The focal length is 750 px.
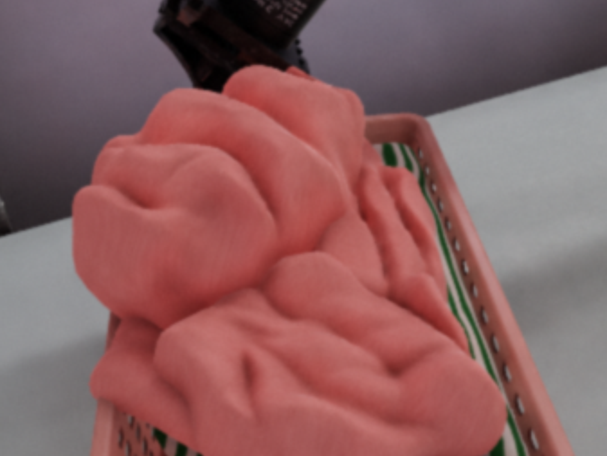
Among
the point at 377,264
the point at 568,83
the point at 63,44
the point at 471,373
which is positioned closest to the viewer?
the point at 471,373

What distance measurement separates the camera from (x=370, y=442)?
277 mm

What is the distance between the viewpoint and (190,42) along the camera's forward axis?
1.425 feet

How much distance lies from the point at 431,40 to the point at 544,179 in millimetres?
225

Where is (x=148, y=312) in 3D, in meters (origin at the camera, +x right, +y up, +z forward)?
(-0.072, -0.039, 0.342)

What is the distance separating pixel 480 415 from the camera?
289 millimetres

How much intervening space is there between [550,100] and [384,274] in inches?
20.80

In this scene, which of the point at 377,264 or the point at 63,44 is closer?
the point at 377,264

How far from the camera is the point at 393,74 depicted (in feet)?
2.649

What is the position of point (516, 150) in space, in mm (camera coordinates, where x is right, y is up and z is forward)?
(199, 73, 712)

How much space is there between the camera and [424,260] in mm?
359

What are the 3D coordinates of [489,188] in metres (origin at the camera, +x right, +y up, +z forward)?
(0.161, 0.035, 0.660)

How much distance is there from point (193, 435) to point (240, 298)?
6.1 centimetres

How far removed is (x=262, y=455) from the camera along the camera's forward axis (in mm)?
287

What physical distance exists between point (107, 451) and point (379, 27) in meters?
0.577

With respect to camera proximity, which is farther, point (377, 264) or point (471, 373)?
point (377, 264)

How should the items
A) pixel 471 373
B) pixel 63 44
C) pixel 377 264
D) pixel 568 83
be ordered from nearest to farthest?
pixel 471 373 → pixel 377 264 → pixel 63 44 → pixel 568 83

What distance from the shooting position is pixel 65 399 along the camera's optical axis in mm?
490

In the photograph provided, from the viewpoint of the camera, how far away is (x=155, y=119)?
1.199 ft

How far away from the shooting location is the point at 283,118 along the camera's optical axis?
0.368 metres

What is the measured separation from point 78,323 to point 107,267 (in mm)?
252

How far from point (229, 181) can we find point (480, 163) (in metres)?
0.429
